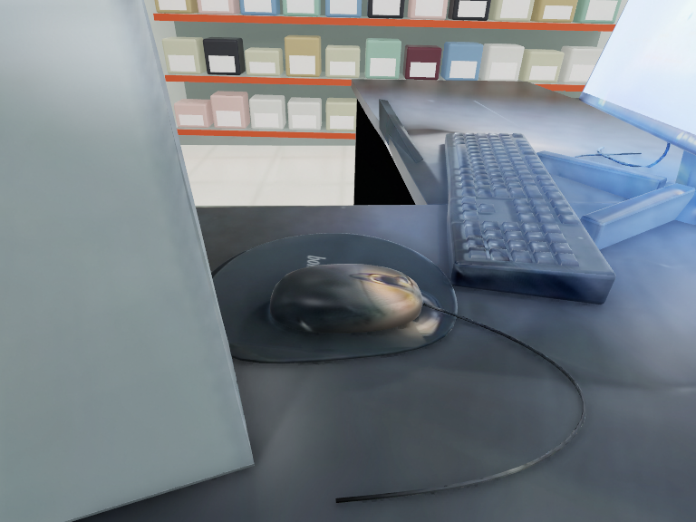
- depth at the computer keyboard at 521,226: 408mm
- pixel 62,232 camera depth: 145mm
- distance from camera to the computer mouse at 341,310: 298mm
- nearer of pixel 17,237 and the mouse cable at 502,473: pixel 17,237
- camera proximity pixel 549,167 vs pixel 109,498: pixel 109,498
